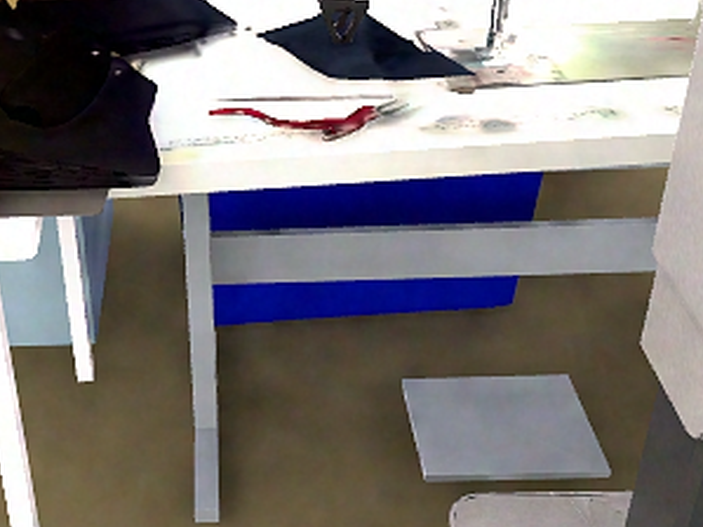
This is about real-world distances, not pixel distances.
(1) Calculate the distance from the spot at pixel (635, 302) to the spot at pixel (15, 483).
Solution: 4.7 ft
(2) Is it the case that the spot at pixel (666, 156) is closer to the camera than the spot at pixel (478, 15)?
Solution: yes
(3) What's the depth to the spot at pixel (683, 67)?
Solution: 4.8 ft
(4) I'm checking: the spot at pixel (635, 302) further than 10 ft from the camera?
Solution: no
(5) How far is the spot at pixel (297, 427) from the spot at pixel (478, 15)?
Solution: 2.6 ft
(6) Say the depth of the spot at pixel (403, 502).
Solution: 6.0 ft
(7) How far would I have to move to get from the spot at pixel (403, 502) to the spot at pixel (683, 67) in a straight line?
Solution: 2.7 ft
(8) Is the spot at pixel (15, 483) located more distant from the camera compared to the spot at pixel (297, 427)?
Solution: no
